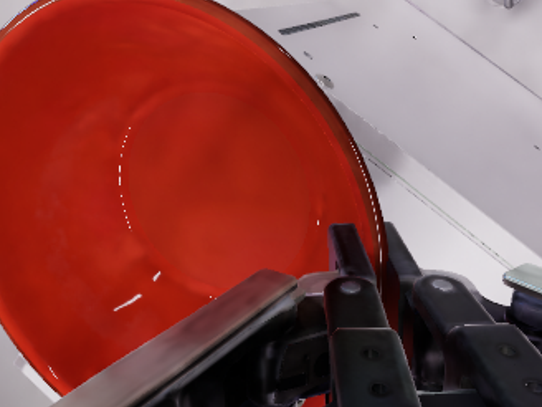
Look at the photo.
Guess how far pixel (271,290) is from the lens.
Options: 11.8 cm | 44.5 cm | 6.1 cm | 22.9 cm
11.8 cm

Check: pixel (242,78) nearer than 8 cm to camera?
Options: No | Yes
No

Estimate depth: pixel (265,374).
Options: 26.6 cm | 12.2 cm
12.2 cm

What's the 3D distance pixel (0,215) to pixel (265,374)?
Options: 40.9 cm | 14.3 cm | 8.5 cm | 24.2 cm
14.3 cm

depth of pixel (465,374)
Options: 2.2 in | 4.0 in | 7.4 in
4.0 in

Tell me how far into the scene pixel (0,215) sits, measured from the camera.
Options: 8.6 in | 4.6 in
8.6 in

